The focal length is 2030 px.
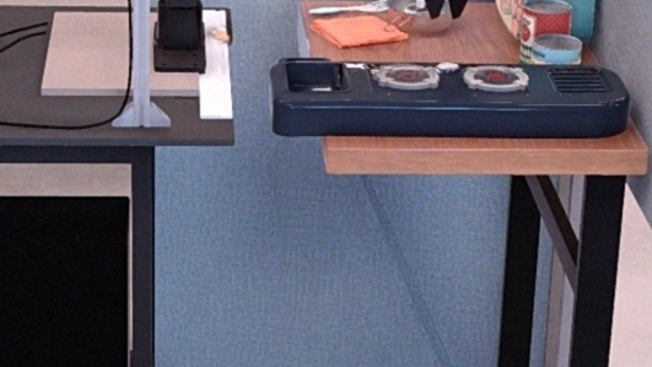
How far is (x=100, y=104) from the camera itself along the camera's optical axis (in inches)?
101.51

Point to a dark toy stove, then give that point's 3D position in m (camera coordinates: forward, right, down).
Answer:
(532, 112), at (2.486, 0.253, -0.087)

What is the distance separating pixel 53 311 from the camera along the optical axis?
105.63 inches

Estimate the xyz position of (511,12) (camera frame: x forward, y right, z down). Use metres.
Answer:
(2.866, 0.263, -0.242)

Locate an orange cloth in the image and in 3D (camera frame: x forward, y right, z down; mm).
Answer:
[338,31], at (2836, 17, -213)

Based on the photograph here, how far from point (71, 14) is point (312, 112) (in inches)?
22.10

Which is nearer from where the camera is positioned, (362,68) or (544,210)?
(362,68)

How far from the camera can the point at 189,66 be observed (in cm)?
267.2

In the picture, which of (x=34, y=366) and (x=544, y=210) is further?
(x=544, y=210)

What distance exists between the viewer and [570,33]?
281.4cm

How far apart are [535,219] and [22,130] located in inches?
37.42

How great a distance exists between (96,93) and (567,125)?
1.985ft

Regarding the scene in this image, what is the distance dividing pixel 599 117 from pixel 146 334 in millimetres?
636

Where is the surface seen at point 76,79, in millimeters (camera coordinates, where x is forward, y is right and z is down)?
(2635, -323, -135)

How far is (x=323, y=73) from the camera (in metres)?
2.604

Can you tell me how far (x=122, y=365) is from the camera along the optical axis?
8.926 ft

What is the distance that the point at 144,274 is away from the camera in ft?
8.395

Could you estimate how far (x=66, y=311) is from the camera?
268.4cm
